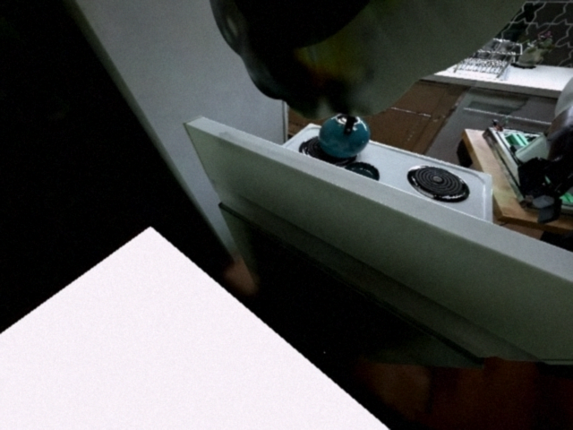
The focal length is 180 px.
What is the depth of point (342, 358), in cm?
102.5
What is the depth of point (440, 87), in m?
1.31
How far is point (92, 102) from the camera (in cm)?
70.1
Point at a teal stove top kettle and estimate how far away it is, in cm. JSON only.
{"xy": [354, 143], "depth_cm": 65.2}
